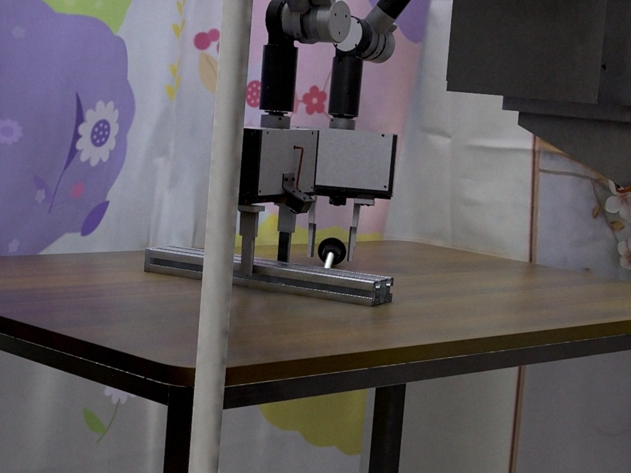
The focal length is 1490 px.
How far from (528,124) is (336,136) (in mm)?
509

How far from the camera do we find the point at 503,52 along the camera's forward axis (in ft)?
4.728

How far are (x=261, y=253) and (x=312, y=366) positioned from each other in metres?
0.736

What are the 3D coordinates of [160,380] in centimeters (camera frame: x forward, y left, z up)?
(131.5, 13.6, -12.7)

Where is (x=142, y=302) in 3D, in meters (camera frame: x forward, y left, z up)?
(1.622, 0.188, -0.072)

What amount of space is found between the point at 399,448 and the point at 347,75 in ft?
2.243

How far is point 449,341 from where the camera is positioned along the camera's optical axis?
153.7cm

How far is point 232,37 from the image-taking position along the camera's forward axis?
1.070 metres

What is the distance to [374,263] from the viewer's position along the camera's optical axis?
211.1 cm

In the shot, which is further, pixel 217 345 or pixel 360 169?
pixel 360 169

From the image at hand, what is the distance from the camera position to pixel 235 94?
107.5cm

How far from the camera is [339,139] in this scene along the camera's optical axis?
1.997 metres

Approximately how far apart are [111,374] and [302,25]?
513 millimetres

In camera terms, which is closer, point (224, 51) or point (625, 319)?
point (224, 51)

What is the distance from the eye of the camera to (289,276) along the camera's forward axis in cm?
176.0

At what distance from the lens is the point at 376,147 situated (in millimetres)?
1993

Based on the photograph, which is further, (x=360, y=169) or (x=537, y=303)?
(x=360, y=169)
